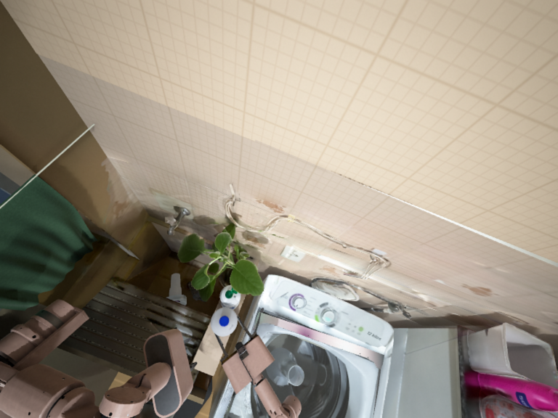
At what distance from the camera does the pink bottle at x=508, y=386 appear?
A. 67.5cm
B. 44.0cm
A
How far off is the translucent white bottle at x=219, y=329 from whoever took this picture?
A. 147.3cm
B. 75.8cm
B
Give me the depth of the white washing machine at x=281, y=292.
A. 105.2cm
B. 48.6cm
A
